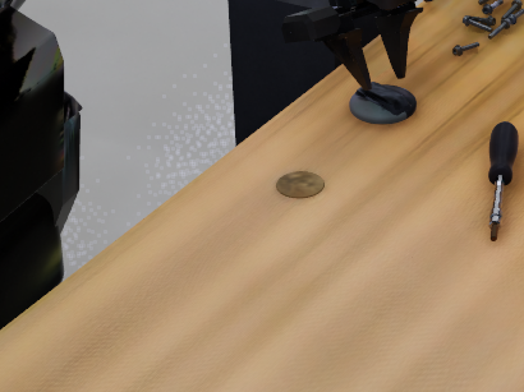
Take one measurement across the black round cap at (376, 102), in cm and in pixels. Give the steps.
Real size ≈ 7.4 cm
Edge pixels: (350, 98), (415, 110)
Size in pixels = sqrt((415 - 350)^2 + (110 - 98)^2) = 66 px
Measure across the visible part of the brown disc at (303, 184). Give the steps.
Real size ≈ 5.0 cm
Edge pixels: (276, 184), (324, 184)
Size in pixels = 324 - 276 = 48 px
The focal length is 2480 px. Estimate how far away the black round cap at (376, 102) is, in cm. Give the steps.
Distance from the camera = focal length * real size / size in pixels = 2480 * 7.4 / 66 = 278.1 cm
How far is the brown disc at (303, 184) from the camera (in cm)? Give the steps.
Distance from the camera = focal length * real size / size in pixels = 2480 * 5.0 / 48 = 258.3 cm
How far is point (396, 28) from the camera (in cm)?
268.6
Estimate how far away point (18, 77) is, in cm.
278.2
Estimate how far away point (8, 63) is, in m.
2.77
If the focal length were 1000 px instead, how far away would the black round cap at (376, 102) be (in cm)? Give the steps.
Distance from the camera = focal length * real size / size in pixels = 1000 * 7.4 / 66 = 112.1 cm
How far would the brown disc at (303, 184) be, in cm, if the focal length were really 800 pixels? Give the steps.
Distance from the camera = focal length * real size / size in pixels = 800 * 5.0 / 48 = 83.3 cm
